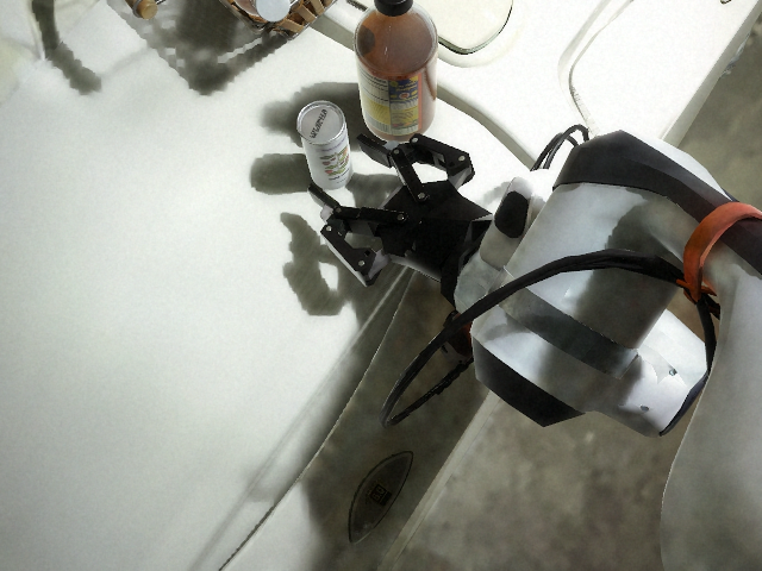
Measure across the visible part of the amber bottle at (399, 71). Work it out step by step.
Actual span ≈ 6.8 cm
Endpoints: (357, 71), (436, 71)
Span in pixels = 436 − 357 = 79 px
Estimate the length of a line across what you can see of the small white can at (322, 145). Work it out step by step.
Actual span ≈ 3.9 cm
Endpoints: (304, 151), (347, 138)
Span in pixels = √((347 − 304)² + (151 − 138)²) = 45 px
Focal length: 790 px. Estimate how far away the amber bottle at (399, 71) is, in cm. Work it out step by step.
Depth = focal length × actual span ÷ span in pixels = 790 × 6.8 ÷ 79 = 68.0 cm
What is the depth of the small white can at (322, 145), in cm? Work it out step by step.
Depth = focal length × actual span ÷ span in pixels = 790 × 3.9 ÷ 45 = 68.5 cm
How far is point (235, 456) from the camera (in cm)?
66.9
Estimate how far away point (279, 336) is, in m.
0.70
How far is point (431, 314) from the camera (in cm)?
73.3
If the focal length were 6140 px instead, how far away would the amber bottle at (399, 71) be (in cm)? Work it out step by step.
Depth = focal length × actual span ÷ span in pixels = 6140 × 6.8 ÷ 79 = 528.5 cm
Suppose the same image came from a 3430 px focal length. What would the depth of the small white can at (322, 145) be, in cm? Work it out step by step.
Depth = focal length × actual span ÷ span in pixels = 3430 × 3.9 ÷ 45 = 297.3 cm
